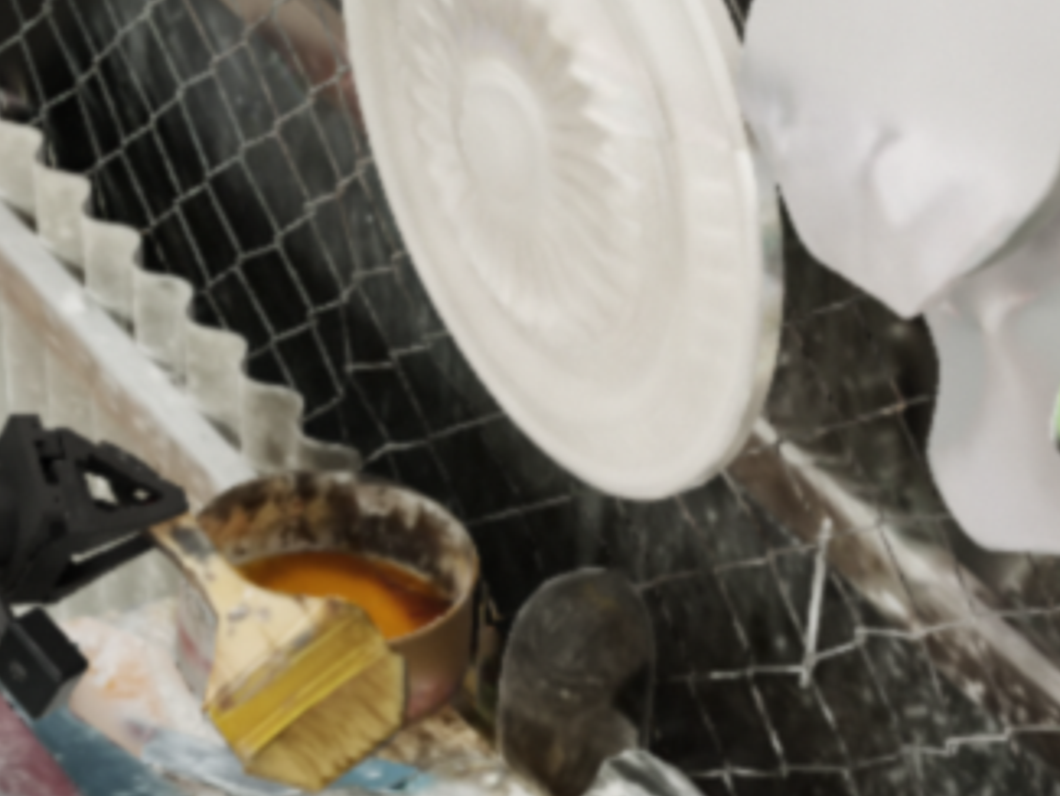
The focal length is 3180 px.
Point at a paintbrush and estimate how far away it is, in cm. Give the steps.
Position in the image: (301, 673)
Edges: (178, 515), (358, 763)
Size in pixels = sqrt((358 - 178)^2 + (763 - 515)^2) = 306 px
Physical size ≈ 16.3 cm
Distance = focal length * physical size / size in pixels = 3180 * 16.3 / 306 = 169.4 cm
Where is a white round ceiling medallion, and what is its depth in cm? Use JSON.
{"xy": [484, 44], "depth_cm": 168.4}
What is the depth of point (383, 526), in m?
2.039
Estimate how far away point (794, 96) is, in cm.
148.7
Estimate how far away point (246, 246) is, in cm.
272.2
